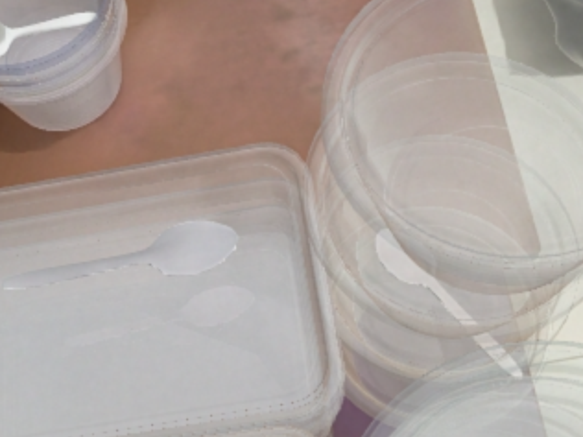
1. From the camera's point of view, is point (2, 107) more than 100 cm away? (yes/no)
No.
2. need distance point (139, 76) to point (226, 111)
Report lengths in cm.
About 7.0 cm.
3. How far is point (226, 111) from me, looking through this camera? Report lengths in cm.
About 60.6 cm.
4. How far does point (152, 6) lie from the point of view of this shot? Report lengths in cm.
About 65.0 cm.
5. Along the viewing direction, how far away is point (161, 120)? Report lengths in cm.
About 60.7 cm.
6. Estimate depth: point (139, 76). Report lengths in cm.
About 62.4 cm.
